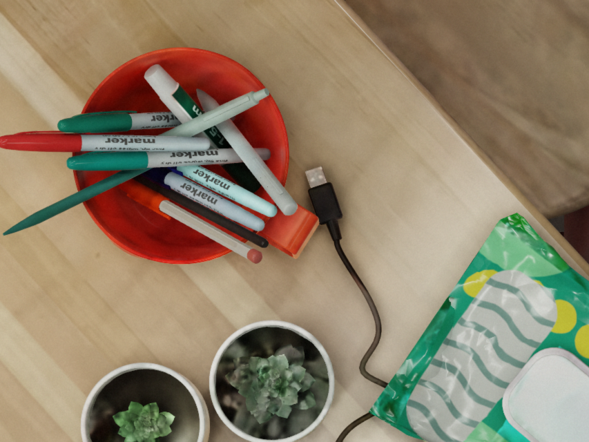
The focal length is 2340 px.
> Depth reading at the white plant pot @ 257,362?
1.5 metres
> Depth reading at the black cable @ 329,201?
1.6 metres
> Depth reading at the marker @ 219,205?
1.5 metres
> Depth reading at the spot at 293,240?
1.5 metres
